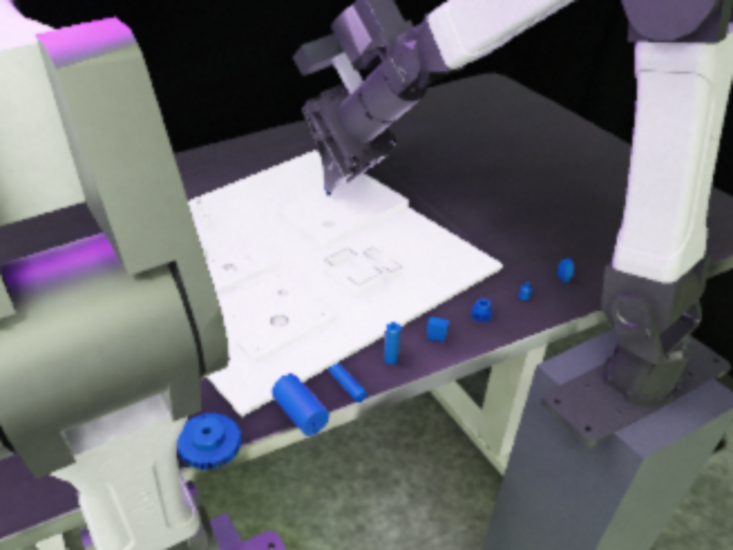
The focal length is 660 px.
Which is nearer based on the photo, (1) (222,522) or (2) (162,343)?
(2) (162,343)

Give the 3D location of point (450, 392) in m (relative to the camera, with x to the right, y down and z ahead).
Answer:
(0.204, 0.299, 1.666)

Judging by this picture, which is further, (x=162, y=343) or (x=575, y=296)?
(x=575, y=296)

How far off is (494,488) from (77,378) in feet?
4.63

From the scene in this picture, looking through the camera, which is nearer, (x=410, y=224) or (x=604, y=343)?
(x=604, y=343)

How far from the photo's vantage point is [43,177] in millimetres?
223

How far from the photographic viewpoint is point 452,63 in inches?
26.08

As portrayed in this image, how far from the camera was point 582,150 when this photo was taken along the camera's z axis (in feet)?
3.57

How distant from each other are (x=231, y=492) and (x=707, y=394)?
1.05 meters

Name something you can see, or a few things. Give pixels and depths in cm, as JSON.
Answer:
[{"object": "large blue cylinder", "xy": [296, 408], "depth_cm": 62.1}, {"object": "large blue gear", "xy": [213, 437], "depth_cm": 59.9}]

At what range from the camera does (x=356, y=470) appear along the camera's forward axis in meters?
1.50

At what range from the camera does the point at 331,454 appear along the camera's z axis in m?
1.53

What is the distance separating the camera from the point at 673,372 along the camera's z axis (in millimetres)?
658

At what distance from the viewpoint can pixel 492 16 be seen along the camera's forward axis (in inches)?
24.46

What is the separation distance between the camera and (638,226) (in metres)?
0.60

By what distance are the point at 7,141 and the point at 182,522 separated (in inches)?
9.97

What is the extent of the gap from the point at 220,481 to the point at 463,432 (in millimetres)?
595

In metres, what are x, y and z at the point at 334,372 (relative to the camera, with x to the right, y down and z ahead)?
(-0.035, 0.103, 0.684)
